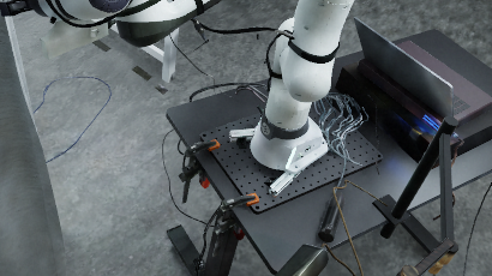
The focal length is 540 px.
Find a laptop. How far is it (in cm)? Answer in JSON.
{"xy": [418, 89], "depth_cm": 154.1}
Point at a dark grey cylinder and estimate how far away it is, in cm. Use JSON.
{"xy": [333, 215], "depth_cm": 137.0}
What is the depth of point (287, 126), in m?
1.377
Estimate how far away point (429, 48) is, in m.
2.029
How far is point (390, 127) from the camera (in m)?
1.636
